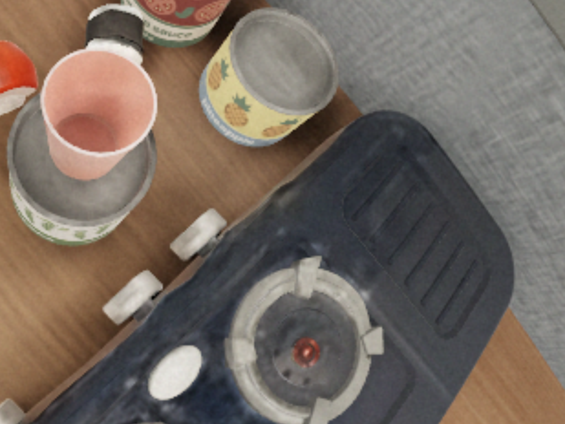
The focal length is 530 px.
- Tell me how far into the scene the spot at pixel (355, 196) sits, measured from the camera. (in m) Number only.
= 0.285
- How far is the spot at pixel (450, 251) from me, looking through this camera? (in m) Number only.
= 0.308
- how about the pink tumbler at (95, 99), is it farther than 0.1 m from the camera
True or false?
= true
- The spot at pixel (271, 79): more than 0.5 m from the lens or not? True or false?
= false
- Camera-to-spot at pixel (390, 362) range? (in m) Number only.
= 0.271
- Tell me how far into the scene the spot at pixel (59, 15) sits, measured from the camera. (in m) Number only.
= 0.273
